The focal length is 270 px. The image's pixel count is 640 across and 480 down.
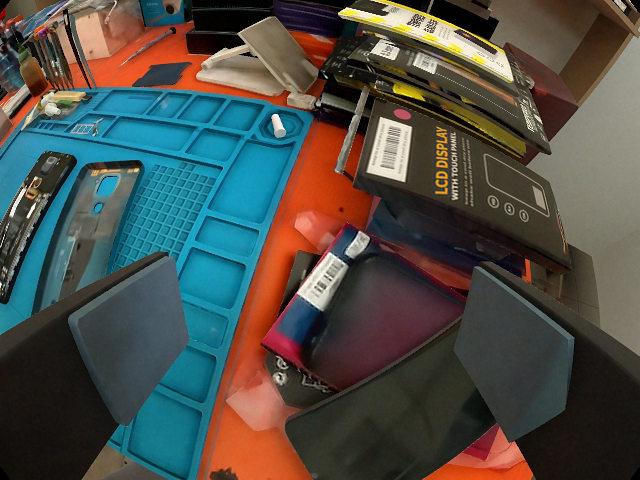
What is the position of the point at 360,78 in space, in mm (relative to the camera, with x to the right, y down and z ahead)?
(32, -126, 184)

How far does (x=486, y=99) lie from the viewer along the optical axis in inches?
6.18

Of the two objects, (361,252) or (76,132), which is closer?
(361,252)

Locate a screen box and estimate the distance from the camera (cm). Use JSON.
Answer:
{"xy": [467, 179], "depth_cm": 14.7}

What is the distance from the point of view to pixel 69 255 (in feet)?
0.479

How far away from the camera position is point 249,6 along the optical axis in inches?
8.70

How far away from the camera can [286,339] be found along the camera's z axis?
14.2 cm

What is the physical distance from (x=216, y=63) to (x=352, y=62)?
0.193 meters

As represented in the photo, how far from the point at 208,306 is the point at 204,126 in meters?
0.157

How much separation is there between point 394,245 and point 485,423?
0.141m

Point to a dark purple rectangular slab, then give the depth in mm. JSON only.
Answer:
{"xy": [354, 338], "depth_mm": 147}

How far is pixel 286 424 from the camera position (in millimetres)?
116

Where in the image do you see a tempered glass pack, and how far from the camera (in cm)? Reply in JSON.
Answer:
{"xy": [510, 118], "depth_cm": 15.2}

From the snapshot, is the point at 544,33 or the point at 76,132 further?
the point at 544,33

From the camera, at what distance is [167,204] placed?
177mm

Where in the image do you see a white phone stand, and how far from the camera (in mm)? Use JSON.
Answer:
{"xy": [222, 68], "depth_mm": 256}

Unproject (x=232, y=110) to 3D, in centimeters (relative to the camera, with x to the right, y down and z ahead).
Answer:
(-8.3, -12.3, 22.7)

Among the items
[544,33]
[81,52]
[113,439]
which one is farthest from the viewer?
[544,33]

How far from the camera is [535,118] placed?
0.166m

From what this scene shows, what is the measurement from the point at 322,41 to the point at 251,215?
0.696ft

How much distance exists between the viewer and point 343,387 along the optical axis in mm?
134

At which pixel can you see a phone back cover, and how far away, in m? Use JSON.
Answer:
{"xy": [64, 264], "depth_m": 0.142}
